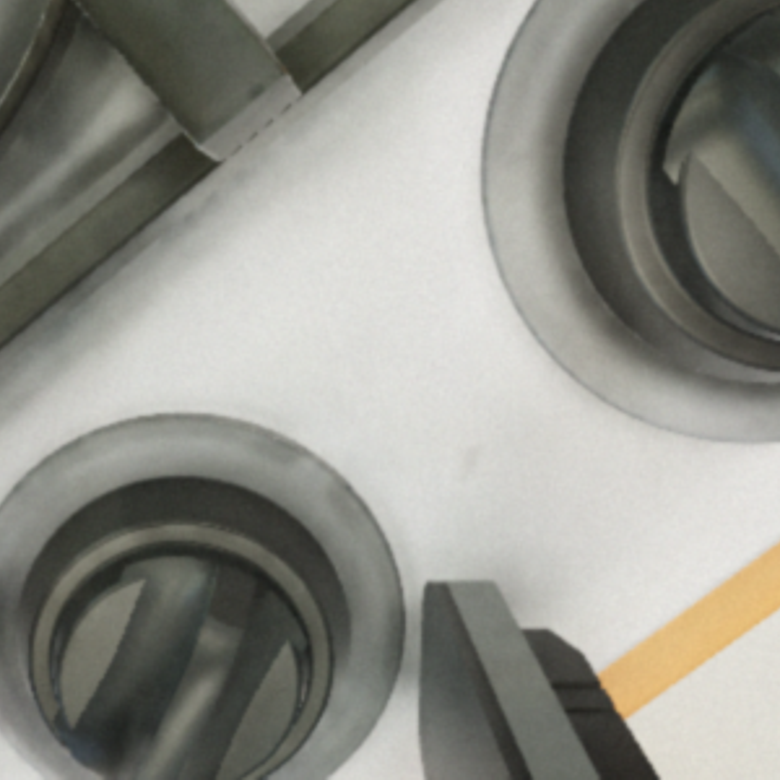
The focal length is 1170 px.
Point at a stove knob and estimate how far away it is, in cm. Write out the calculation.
Position in the image: (170, 627)
Edges: (16, 627), (350, 627)
Size in pixels = 350 − 16 = 334 px
True size ≈ 3.5 cm
Depth = focal length × true size ÷ size in pixels = 1170 × 3.5 ÷ 334 = 12.3 cm
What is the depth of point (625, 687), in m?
0.148
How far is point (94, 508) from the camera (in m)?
0.124
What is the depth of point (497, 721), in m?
0.094
